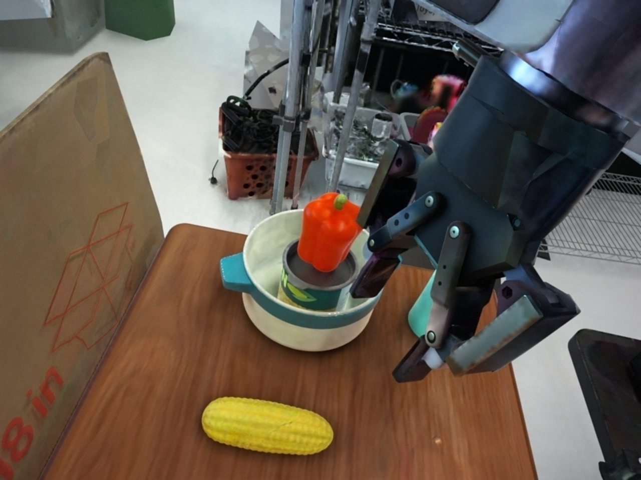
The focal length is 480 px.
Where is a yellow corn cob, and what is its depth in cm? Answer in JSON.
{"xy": [242, 429], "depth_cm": 32.1}
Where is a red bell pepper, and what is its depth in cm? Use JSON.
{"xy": [320, 225], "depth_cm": 36.0}
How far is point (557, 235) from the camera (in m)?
1.86
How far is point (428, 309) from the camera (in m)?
0.42
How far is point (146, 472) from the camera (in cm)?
31.8
